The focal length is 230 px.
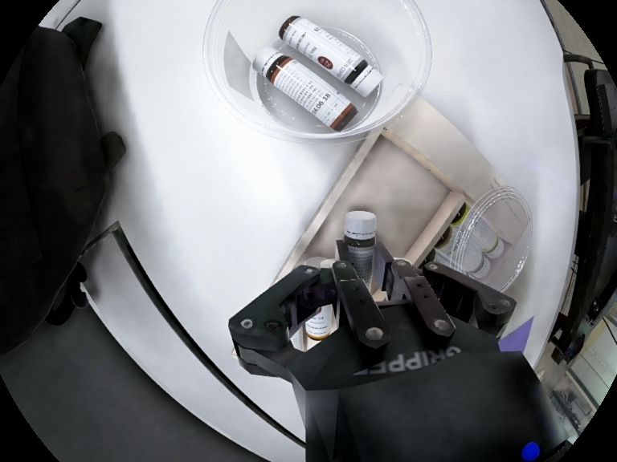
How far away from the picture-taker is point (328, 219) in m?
0.19

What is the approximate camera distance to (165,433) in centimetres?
24.8

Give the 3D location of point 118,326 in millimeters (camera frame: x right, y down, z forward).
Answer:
(-276, 138, 242)

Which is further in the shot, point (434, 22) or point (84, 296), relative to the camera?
point (84, 296)

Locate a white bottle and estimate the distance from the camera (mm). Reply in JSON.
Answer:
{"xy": [296, 76], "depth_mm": 128}

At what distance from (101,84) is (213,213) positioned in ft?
0.64

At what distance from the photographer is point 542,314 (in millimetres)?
241

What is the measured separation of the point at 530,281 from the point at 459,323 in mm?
280

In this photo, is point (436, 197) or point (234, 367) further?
point (234, 367)

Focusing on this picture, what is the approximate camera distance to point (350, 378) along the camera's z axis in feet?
0.20

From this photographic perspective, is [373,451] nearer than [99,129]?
Yes

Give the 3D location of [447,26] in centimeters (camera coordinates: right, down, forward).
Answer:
(12.5, -18.4, 12.5)

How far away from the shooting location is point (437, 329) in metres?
0.07

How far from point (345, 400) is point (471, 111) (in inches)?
8.90

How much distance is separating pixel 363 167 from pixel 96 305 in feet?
1.29

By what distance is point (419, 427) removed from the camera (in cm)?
2.8

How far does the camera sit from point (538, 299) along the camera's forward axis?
0.746 ft

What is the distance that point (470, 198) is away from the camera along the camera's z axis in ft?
0.50
